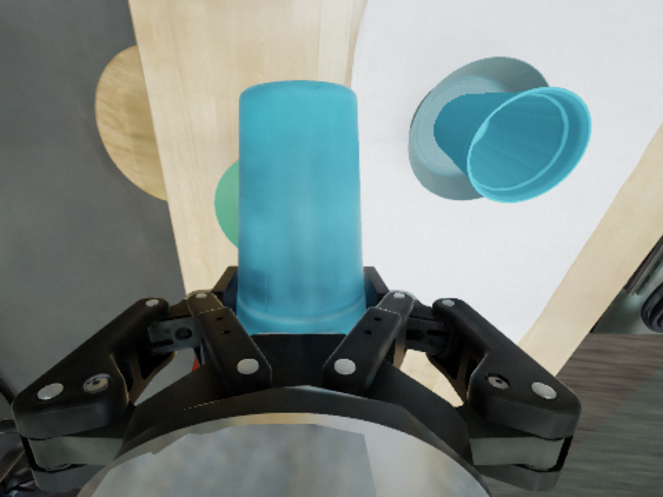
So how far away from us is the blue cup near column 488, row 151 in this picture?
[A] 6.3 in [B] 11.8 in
[B]
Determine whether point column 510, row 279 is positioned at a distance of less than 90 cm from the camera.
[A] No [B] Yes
[B]
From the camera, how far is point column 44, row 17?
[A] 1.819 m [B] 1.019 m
[B]
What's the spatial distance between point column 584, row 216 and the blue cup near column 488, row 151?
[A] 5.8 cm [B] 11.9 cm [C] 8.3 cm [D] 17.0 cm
[D]
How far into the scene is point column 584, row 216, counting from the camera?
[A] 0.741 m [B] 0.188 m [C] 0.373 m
[C]
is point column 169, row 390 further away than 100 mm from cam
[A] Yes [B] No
[B]
